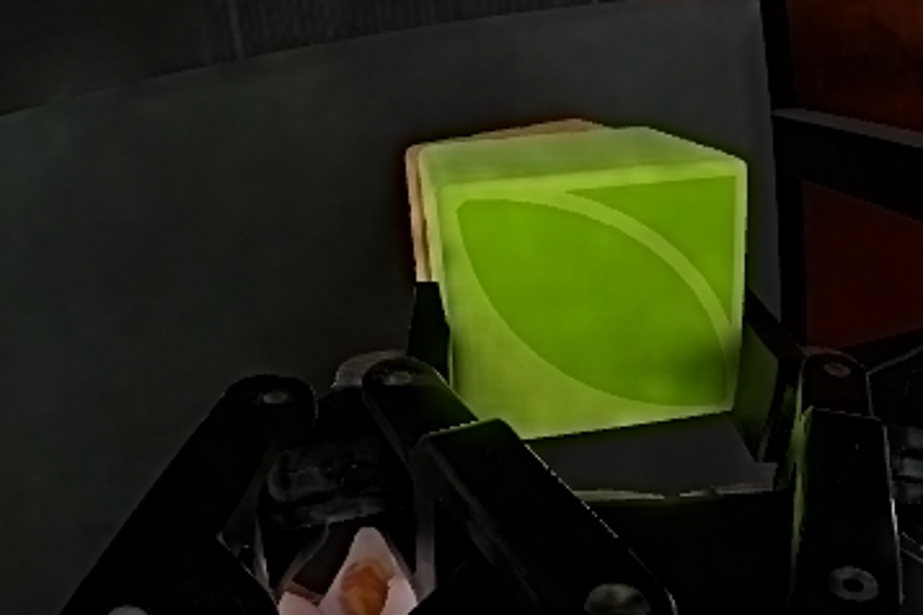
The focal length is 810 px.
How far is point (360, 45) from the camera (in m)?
0.238
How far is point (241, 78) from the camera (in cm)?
23.7
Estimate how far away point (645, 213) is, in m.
0.136
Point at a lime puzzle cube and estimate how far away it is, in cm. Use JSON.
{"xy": [575, 239], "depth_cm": 13.6}
